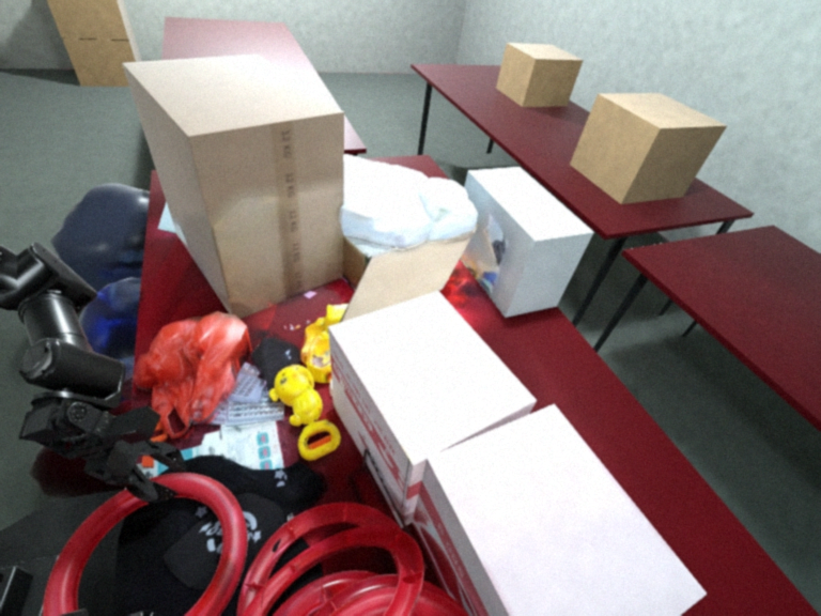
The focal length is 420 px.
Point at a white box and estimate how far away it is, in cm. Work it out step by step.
Location: (513, 235)
Opposite edges: (476, 279), (551, 194)
Size in the image = √((551 − 476)² + (279 − 194)²) = 113 px
Physical size ≈ 35.2 cm
Distance from the camera = focal length × physical size / size in the image = 420 × 35.2 / 113 = 130.8 cm
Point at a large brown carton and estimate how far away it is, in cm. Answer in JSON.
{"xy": [260, 189], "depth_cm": 99.0}
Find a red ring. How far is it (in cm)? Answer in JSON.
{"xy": [233, 527], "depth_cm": 76.2}
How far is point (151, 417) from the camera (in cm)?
66.7
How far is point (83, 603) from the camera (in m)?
1.053
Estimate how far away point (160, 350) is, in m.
0.969
